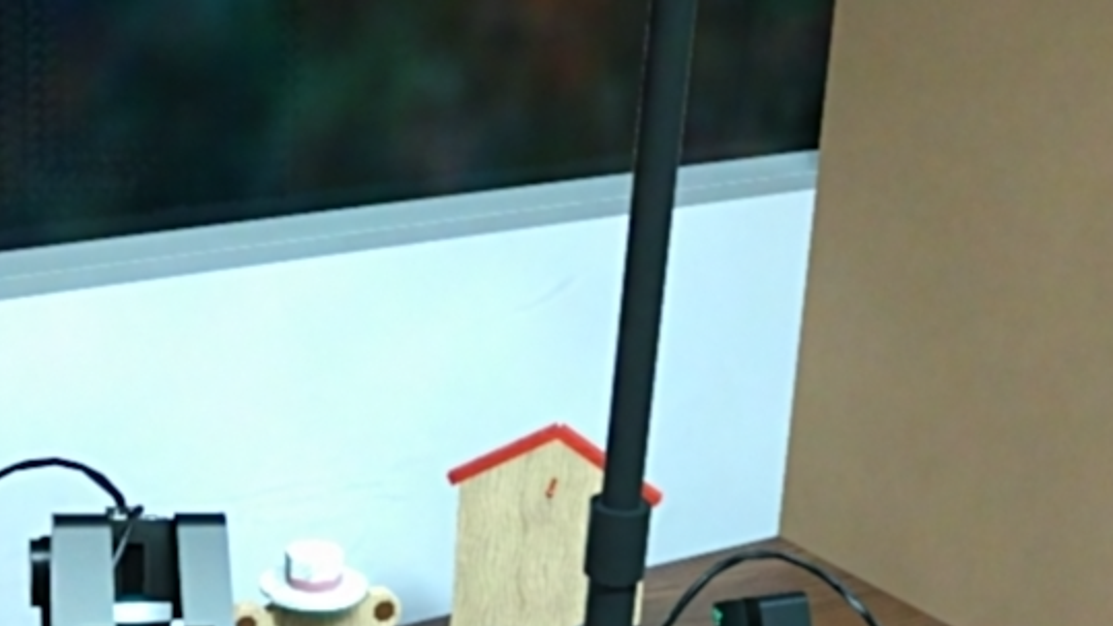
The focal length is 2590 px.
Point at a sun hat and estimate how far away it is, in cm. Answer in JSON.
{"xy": [312, 569], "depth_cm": 172.0}
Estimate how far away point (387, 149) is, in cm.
221.9
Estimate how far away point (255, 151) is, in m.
2.138
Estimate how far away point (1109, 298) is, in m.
2.197
